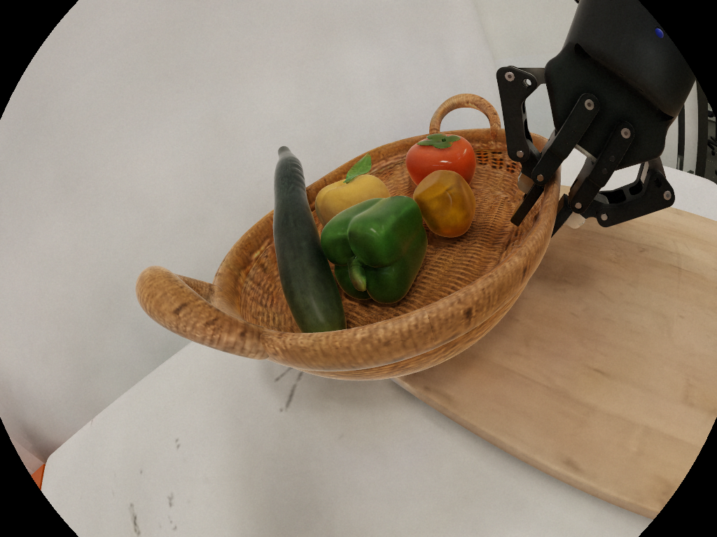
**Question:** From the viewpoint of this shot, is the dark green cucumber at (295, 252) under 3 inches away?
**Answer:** no

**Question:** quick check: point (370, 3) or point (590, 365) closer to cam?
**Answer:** point (590, 365)

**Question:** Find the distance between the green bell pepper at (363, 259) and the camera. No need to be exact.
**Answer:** 7 inches

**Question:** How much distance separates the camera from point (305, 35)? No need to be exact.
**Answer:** 16 inches

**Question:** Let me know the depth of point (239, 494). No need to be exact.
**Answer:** 6 inches

